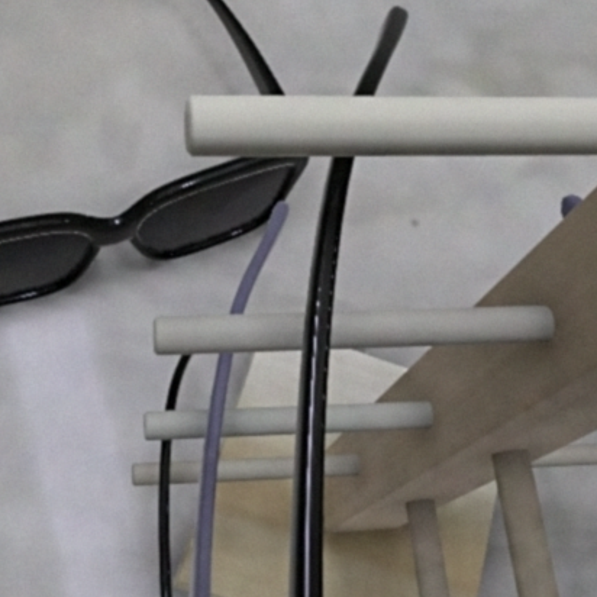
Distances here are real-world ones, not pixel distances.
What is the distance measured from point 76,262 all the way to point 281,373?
82 millimetres

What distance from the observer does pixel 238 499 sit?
0.316 metres

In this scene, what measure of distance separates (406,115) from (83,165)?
0.293 metres

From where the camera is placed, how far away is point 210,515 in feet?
0.613

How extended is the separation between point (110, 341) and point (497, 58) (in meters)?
0.218

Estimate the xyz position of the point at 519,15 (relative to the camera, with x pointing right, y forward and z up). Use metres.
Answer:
(0.104, 0.438, 0.134)

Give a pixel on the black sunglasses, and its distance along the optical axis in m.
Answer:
(203,209), 0.334 m

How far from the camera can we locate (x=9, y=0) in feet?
1.263

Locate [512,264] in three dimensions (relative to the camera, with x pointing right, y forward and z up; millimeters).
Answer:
(85, 389, 15)

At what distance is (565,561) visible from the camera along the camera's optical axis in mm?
351

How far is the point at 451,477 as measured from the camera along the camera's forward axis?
235 millimetres

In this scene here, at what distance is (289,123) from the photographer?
0.088 metres

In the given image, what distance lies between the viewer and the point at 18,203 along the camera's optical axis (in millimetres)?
354

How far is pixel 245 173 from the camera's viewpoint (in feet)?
1.062
